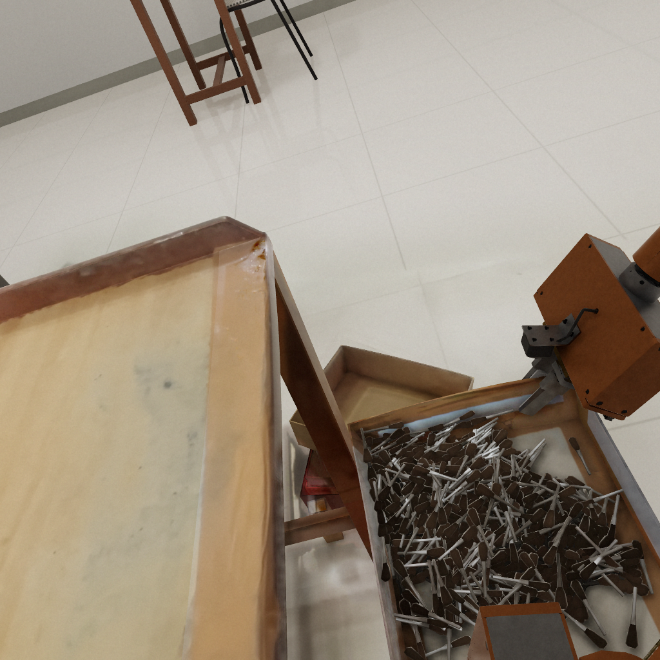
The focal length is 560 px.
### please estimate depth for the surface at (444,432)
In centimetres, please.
It's 59.0 cm away.

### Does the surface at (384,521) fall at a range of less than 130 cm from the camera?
Yes.

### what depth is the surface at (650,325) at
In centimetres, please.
43.8 cm from the camera.

